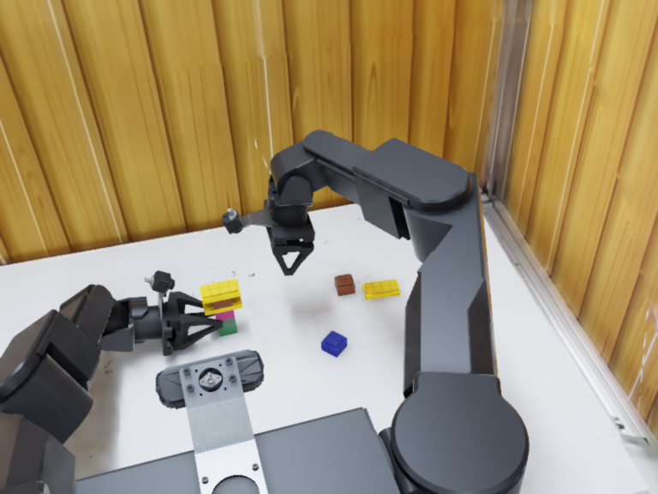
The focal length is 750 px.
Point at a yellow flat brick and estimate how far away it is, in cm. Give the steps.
Location: (206, 292)
Endpoints: (201, 295), (239, 287)
Size in the image = sqrt((239 - 201)^2 + (295 - 287)^2) = 39 px
Physical size ≈ 6.3 cm
Depth = focal length * physical size / size in the image = 750 * 6.3 / 39 = 121.2 cm
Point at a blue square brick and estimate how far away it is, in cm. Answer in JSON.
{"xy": [337, 340], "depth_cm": 125.2}
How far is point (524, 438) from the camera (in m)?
0.650
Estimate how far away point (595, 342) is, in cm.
131.0
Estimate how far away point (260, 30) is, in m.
1.274
